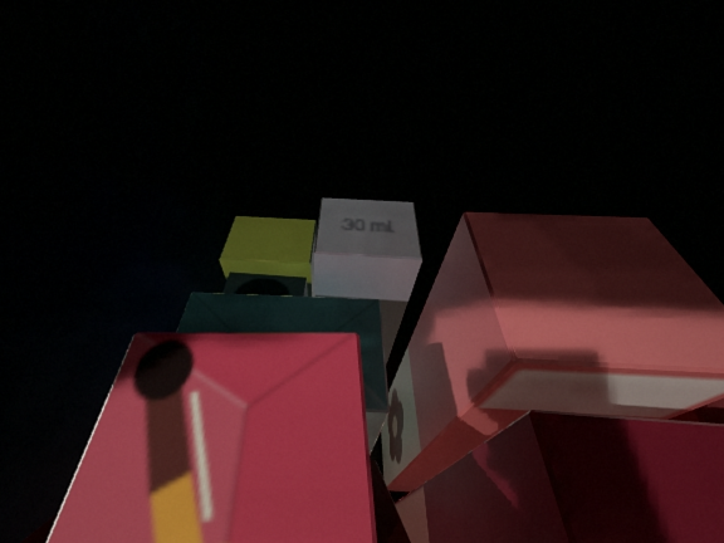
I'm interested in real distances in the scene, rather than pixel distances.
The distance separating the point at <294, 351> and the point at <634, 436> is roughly 7 cm.
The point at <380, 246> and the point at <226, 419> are 11 cm apart.
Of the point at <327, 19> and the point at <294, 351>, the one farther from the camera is the point at <327, 19>.
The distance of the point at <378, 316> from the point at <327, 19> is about 21 cm.
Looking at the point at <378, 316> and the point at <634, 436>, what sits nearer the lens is the point at <634, 436>.
